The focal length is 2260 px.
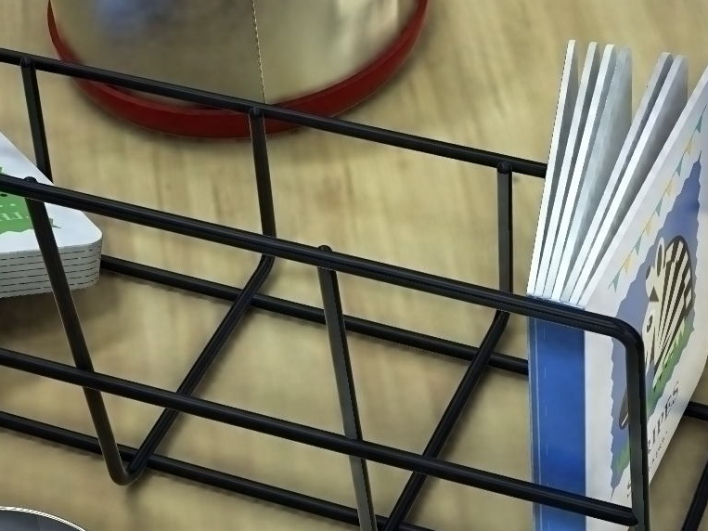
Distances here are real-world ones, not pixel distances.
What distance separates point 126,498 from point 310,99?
0.14m

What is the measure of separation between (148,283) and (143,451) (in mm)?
66

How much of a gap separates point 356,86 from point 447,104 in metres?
0.03

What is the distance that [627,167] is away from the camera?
47.5 centimetres

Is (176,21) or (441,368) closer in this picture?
(441,368)

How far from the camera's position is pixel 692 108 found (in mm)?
488

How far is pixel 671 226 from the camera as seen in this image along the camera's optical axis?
497 mm

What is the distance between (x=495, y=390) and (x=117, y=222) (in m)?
0.12

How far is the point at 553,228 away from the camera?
0.46 m

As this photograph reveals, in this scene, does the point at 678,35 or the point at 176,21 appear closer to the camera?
the point at 176,21

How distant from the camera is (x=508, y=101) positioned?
656mm

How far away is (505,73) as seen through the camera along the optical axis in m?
0.67

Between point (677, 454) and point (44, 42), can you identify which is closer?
point (677, 454)

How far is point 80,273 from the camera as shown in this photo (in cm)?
58.2

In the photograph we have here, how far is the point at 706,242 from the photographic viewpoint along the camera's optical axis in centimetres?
53.3

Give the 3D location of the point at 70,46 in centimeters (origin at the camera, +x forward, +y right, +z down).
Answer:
(65.9, -8.3, -6.4)

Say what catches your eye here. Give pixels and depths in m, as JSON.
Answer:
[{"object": "black wire rack", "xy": [129, 213], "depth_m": 0.466}]

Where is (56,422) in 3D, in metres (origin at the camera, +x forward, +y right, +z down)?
(0.576, -0.076, 0.040)
